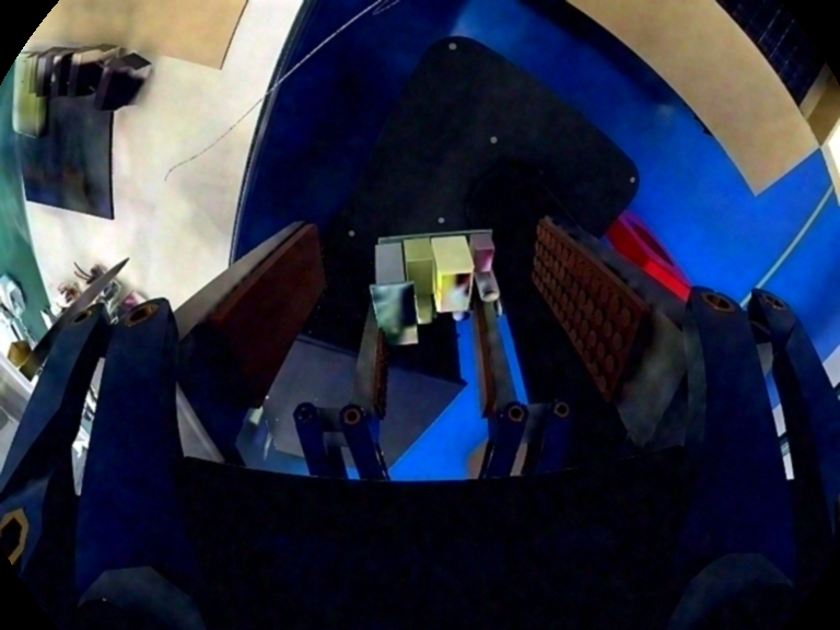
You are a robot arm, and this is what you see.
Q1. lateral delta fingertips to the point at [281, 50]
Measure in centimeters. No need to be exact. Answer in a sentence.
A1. To be in line with the point at [281, 50], the fingertips should slide 10 cm to the left.

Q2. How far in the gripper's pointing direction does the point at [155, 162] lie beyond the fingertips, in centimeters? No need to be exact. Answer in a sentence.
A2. Moving straight along its axis, the tool tip reaches the level of the point at [155, 162] after 15 cm.

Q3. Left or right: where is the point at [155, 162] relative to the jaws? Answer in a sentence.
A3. With respect to the fingers, the point at [155, 162] is located on the left.

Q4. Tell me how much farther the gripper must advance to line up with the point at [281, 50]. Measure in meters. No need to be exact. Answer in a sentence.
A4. Looking down the gripper's axis, the fingertips are behind the point at [281, 50] by 0.14 m.

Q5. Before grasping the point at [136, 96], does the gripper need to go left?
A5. Yes.

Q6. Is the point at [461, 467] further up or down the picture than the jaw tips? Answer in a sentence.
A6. In the picture, the point at [461, 467] appears further down.

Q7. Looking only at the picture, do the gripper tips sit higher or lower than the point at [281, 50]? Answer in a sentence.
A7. The gripper tips are lower in the picture.

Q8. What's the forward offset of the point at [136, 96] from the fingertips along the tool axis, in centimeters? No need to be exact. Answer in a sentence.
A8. The approach depth from the fingertips to the point at [136, 96] is about 13 cm.

